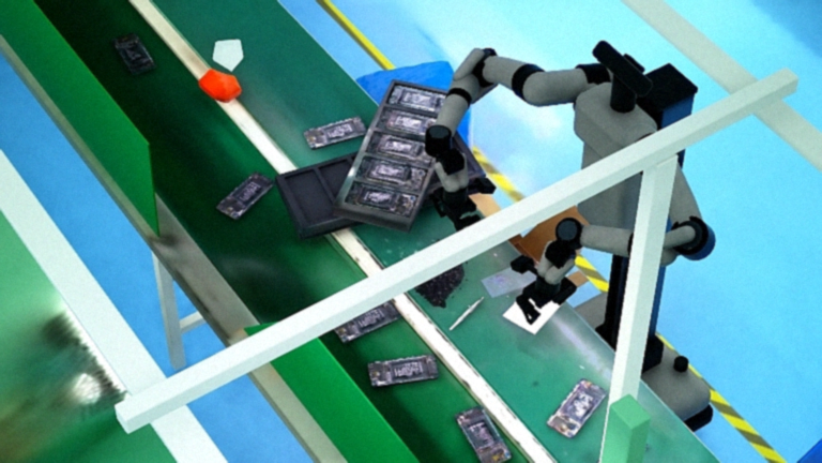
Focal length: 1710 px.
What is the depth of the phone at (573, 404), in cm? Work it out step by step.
True span ≈ 7.6 cm
Edges: (565, 398), (589, 417)
Span in pixels = sqrt((589 - 565)^2 + (417 - 398)^2) = 31 px
Distance from the camera = focal length * true span / span in pixels = 1710 * 7.6 / 31 = 419.2 cm
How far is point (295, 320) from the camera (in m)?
2.66
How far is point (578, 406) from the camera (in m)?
4.04
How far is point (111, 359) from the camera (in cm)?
264.9
